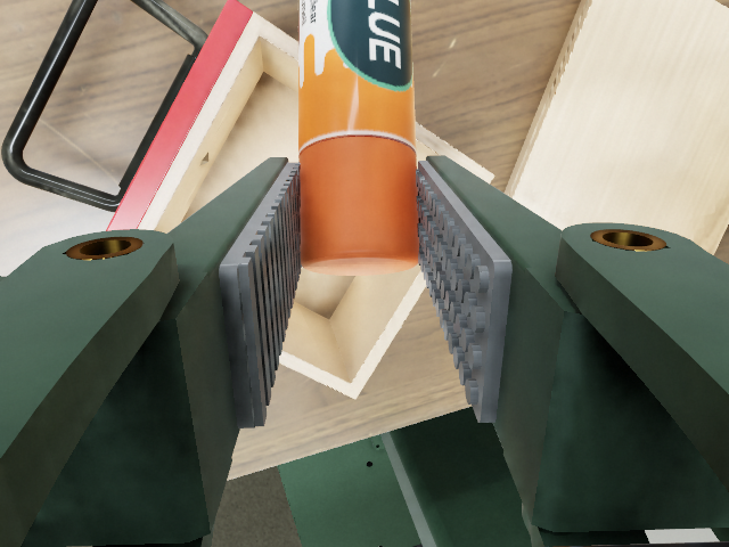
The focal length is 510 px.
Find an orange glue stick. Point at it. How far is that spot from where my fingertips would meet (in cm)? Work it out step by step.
Where the fingertips would meet: pixel (358, 209), depth ~ 11.9 cm
Orange glue stick: pixel (349, 92), depth ~ 10.7 cm
Forward = object depth - fingertip depth = 10.7 - 11.9 = -1.2 cm
Right of the fingertips ~ -0.2 cm
Down from the fingertips ~ -2.3 cm
Total distance = sqrt(forward**2 + right**2 + down**2) = sqrt((-1.2)**2 + (-0.2)**2 + (-2.3)**2) = 2.6 cm
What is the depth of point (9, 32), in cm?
24.5
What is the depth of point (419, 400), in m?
0.33
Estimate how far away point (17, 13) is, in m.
0.24
